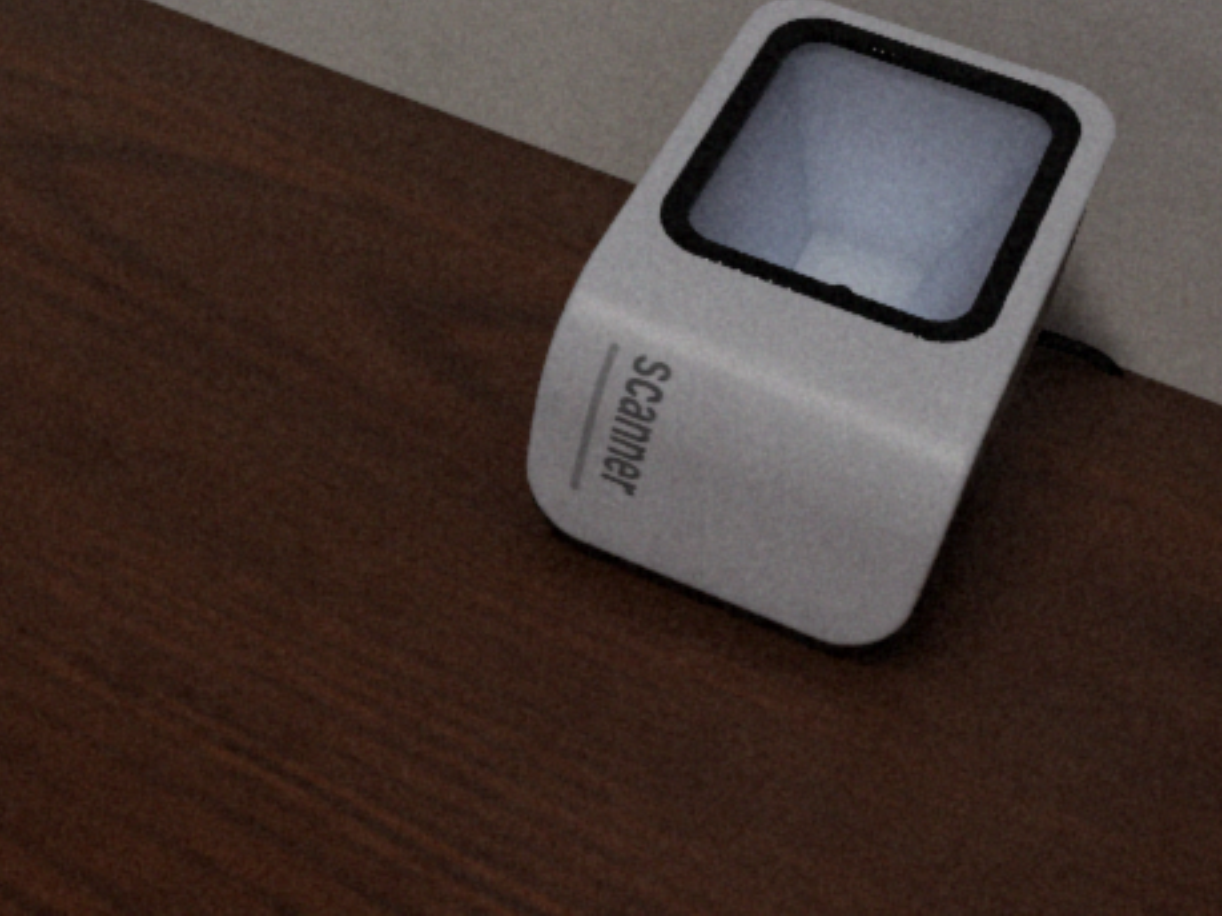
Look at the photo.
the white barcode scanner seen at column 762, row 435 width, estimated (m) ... 0.089
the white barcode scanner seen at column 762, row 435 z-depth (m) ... 0.410
